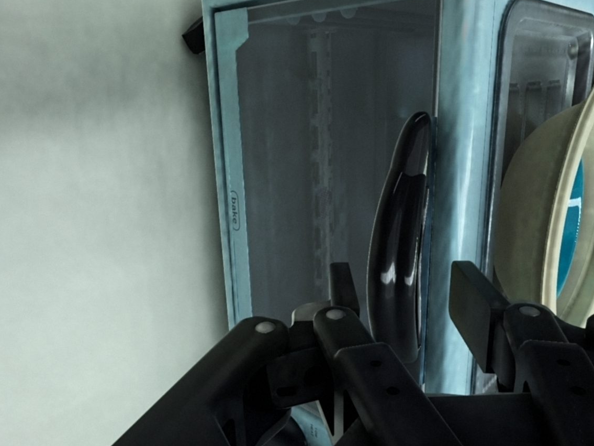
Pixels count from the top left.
Looking at pixel column 101, row 406 and pixel column 522, row 435, the camera sits closer to pixel column 522, row 435.
Of the two, pixel column 73, row 100 and pixel column 517, row 431, the farther is pixel column 73, row 100.
Pixel column 407, row 347 has a depth from the camera of 21 centimetres.
Between pixel column 314, row 376 and pixel column 461, row 433, the more distant from the lens is pixel column 314, row 376.
Going straight from pixel column 461, row 433 to pixel column 101, row 406 covers 30 centimetres.
